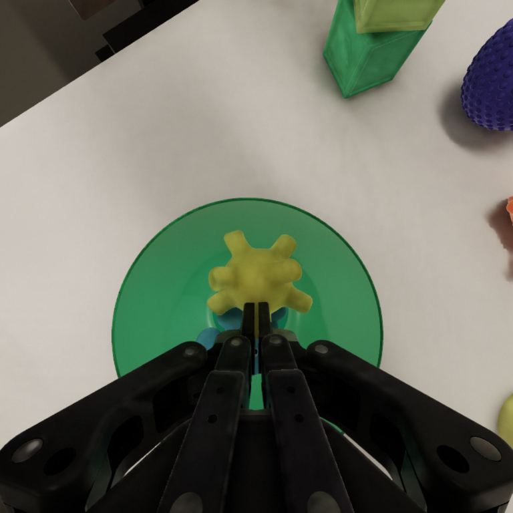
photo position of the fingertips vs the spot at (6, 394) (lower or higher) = higher
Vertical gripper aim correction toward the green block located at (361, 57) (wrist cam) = up
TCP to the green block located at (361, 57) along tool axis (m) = 0.093
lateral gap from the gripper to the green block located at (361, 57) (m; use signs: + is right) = 0.086
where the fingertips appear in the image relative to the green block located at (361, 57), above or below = below
